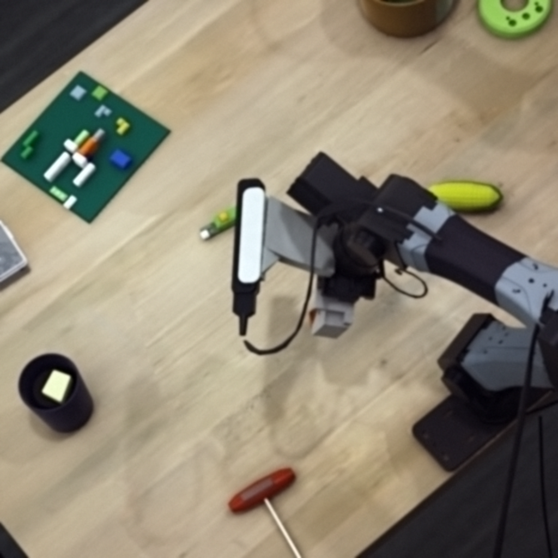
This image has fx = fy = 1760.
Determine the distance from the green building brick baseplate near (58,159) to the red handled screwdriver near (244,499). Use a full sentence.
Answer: distance from the green building brick baseplate near (58,159) to the red handled screwdriver near (244,499) is roughly 0.53 m
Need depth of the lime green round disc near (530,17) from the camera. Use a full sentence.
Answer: From the viewpoint of this photo, the lime green round disc near (530,17) is 2.22 m away.
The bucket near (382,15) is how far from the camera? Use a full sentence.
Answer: The camera is separated from the bucket near (382,15) by 2.21 m.
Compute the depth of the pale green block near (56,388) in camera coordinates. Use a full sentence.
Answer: The estimated depth of the pale green block near (56,388) from the camera is 2.03 m.
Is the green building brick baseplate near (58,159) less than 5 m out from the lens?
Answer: Yep
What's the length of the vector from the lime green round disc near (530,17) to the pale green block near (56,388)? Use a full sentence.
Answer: The estimated distance from the pale green block near (56,388) to the lime green round disc near (530,17) is 0.76 m.
